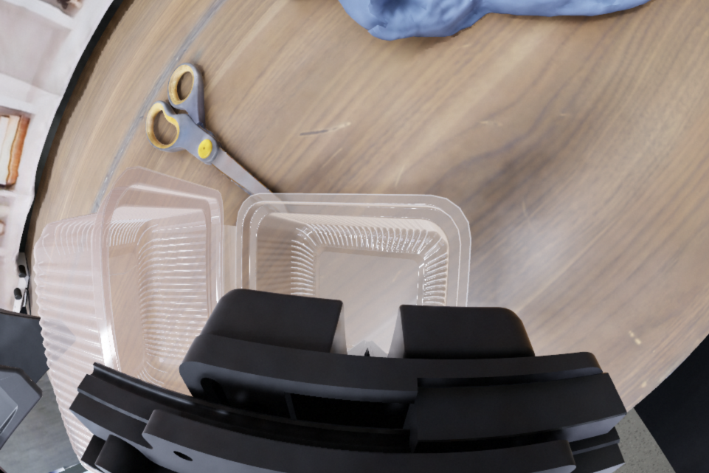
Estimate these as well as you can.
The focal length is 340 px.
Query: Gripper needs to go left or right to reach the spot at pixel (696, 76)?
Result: right
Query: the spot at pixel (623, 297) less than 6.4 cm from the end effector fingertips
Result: no
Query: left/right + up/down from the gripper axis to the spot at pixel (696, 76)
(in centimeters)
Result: right: 21.0 cm; up: 14.3 cm
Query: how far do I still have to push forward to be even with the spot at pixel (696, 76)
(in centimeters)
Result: 6.2 cm
